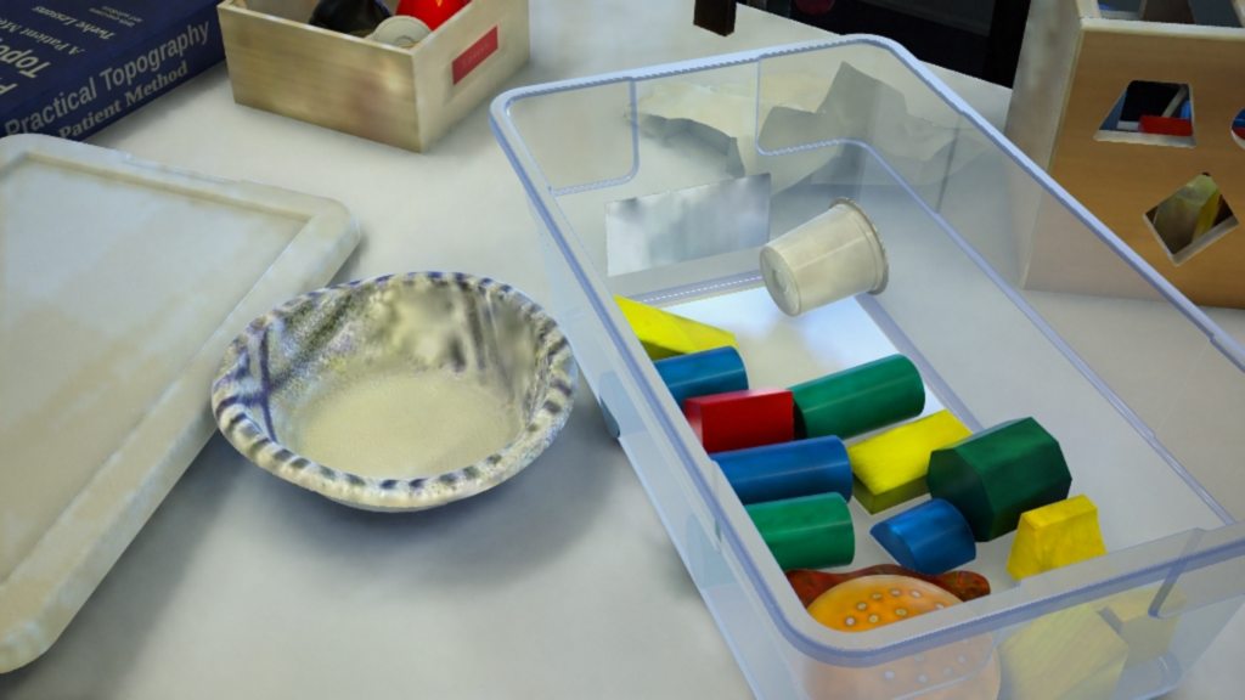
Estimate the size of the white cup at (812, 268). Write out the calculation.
Actual size ≈ 6.0 cm
Edges: (768, 291), (878, 235)
Size in pixels = √((878 - 768)² + (291 - 235)²) = 123 px
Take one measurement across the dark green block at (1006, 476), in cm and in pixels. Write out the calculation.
Actual size ≈ 4.8 cm
Edges: (947, 501), (1063, 454)
Size in pixels = √((1063 - 947)² + (501 - 454)²) = 125 px
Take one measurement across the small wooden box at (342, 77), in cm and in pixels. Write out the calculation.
Actual size ≈ 16.5 cm
Edges: (230, 77), (509, 77)
Size in pixels = 509 - 230 = 279 px
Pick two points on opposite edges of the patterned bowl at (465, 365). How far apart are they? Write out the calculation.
Actual size ≈ 14.7 cm
Edges: (216, 423), (576, 364)
Size in pixels = √((576 - 216)² + (423 - 364)²) = 365 px
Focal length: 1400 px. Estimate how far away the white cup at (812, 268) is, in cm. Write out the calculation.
Distance from the camera = focal length · actual size / size in pixels = 1400 · 6.0 / 123 = 68.3 cm
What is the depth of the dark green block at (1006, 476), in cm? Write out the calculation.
Distance from the camera = focal length · actual size / size in pixels = 1400 · 4.8 / 125 = 53.8 cm
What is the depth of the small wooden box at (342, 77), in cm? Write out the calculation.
Distance from the camera = focal length · actual size / size in pixels = 1400 · 16.5 / 279 = 82.8 cm
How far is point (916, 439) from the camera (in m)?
0.58
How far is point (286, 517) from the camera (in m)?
0.57
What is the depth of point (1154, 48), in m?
0.61
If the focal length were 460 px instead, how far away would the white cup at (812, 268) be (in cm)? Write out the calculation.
Distance from the camera = focal length · actual size / size in pixels = 460 · 6.0 / 123 = 22.4 cm
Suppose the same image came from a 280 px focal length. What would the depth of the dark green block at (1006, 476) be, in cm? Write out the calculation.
Distance from the camera = focal length · actual size / size in pixels = 280 · 4.8 / 125 = 10.8 cm
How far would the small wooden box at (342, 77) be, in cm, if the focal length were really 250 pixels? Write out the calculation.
Distance from the camera = focal length · actual size / size in pixels = 250 · 16.5 / 279 = 14.8 cm
